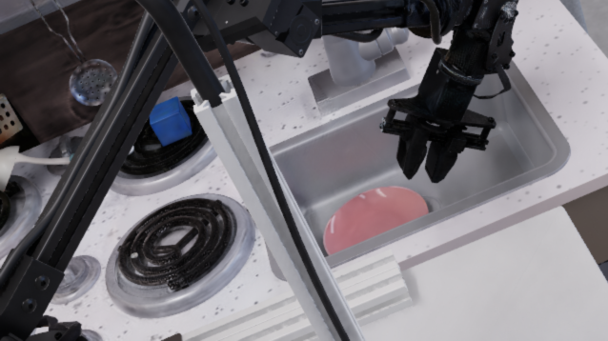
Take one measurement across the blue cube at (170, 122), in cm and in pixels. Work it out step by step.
Actual span ≈ 4.0 cm
Opposite edges: (162, 102), (178, 140)
Span in pixels = √((178 − 162)² + (140 − 102)²) = 41 px
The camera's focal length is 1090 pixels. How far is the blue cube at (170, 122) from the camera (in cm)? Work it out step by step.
Depth = focal length × actual span / span in pixels = 1090 × 4.0 / 41 = 106.3 cm
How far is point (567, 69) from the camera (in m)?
0.960
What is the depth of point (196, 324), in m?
0.866
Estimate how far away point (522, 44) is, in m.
1.011
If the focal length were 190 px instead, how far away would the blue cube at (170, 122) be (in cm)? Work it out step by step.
Depth = focal length × actual span / span in pixels = 190 × 4.0 / 41 = 18.5 cm
